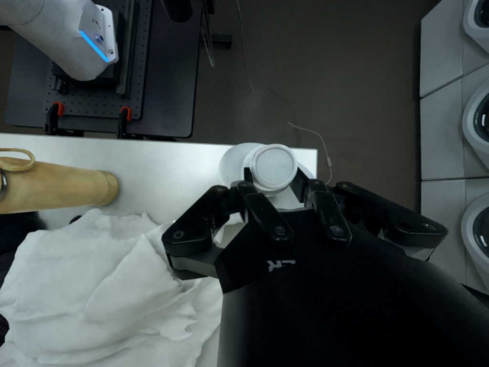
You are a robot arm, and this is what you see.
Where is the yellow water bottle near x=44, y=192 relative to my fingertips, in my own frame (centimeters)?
37 left, 7 down, 9 forward
